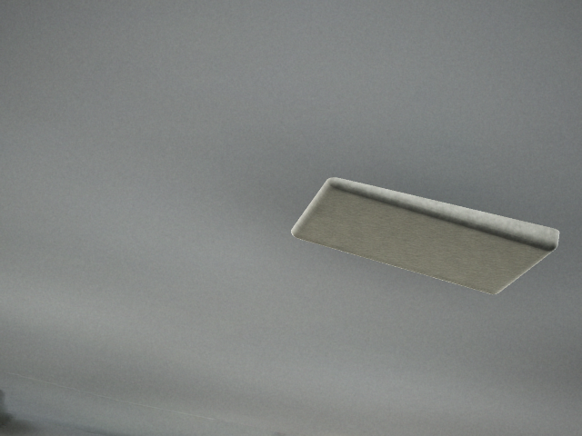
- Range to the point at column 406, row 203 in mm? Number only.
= 626
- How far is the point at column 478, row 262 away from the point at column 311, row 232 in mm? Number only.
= 87
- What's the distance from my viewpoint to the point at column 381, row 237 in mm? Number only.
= 665
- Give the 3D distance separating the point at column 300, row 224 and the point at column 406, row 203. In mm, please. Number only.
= 70
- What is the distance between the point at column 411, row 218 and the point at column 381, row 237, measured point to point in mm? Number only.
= 32
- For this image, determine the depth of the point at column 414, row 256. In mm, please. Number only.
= 678
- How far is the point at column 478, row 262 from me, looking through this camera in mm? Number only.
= 669
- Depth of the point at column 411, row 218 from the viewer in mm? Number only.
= 637
